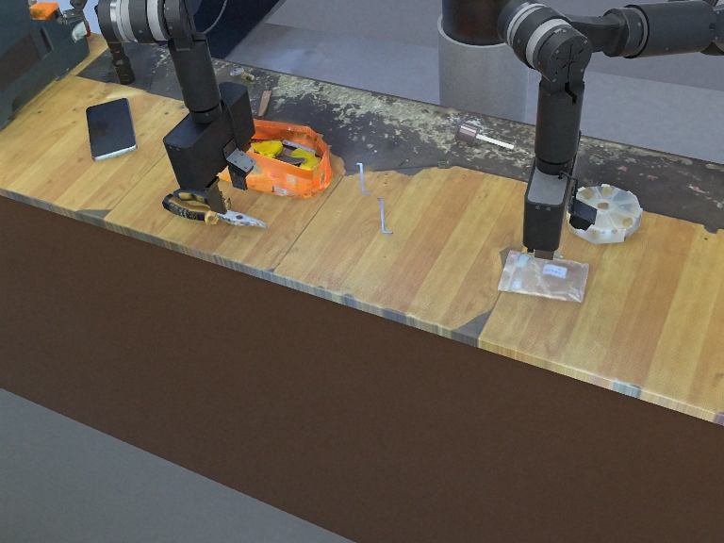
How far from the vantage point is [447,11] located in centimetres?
152.8

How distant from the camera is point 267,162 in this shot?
125.2cm

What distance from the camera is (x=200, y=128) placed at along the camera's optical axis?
1.076 metres

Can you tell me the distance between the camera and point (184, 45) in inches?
39.46

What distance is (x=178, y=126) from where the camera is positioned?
1.083m

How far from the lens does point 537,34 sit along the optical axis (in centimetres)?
86.1

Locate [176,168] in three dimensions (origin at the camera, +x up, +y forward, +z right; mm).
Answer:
(135, 1087, -242)

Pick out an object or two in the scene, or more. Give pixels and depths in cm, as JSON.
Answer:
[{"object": "black phone", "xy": [111, 137], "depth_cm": 140.0}, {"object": "lock cylinder", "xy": [465, 130], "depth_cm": 129.4}, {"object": "small clear plastic bag", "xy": [540, 284], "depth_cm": 109.5}, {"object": "yellow plastic fob", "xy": [262, 146], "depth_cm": 132.2}]

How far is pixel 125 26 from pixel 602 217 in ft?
2.183

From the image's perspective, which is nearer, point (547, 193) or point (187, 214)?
point (547, 193)

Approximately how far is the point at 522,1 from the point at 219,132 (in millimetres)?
428

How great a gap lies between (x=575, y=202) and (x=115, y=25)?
1.929ft

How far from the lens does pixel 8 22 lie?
1.416 m

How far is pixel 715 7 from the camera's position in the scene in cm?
100.5

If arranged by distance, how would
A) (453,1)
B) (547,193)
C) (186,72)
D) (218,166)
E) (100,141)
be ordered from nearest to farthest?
(547,193) → (186,72) → (218,166) → (100,141) → (453,1)

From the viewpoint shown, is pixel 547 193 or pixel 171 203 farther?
pixel 171 203

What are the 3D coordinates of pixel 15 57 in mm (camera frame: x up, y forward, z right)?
(374, 1449, -604)

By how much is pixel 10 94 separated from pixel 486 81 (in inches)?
33.94
